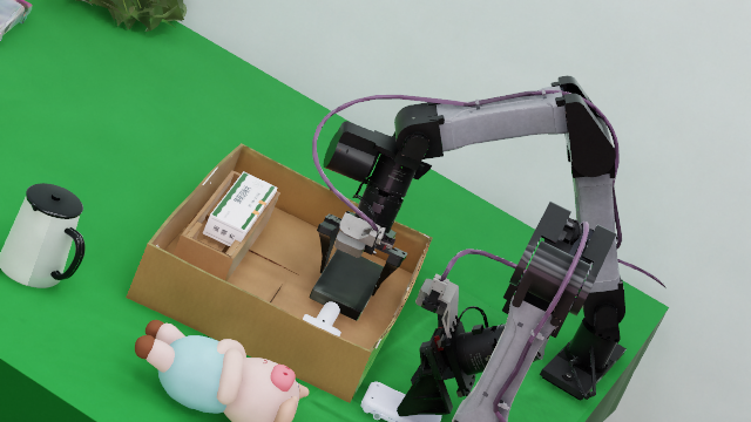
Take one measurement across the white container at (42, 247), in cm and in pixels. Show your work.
True size ~ 10.7 cm
Opposite edges: (8, 235), (82, 261)
Size in pixels = sqrt((82 - 8)**2 + (261 - 235)**2) = 78 px
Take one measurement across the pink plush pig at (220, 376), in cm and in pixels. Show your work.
True size ~ 21.5 cm
Opposite edges: (134, 349), (297, 401)
Size in pixels = sqrt((297 - 134)**2 + (401 - 349)**2) = 171 px
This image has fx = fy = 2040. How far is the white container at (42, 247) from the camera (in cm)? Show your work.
Depth = focal length * true size / size in pixels = 2040 * 10.7 / 78 = 279.8 cm
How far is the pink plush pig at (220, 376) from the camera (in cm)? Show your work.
Depth = focal length * true size / size in pixels = 2040 * 21.5 / 171 = 256.5 cm
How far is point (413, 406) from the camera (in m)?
2.731
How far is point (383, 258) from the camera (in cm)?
314.7
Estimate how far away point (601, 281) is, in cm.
300.2
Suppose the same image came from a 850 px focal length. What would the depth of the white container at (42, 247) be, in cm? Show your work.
Depth = focal length * true size / size in pixels = 850 * 10.7 / 78 = 116.6 cm
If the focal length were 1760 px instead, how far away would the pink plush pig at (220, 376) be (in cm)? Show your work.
Depth = focal length * true size / size in pixels = 1760 * 21.5 / 171 = 221.3 cm
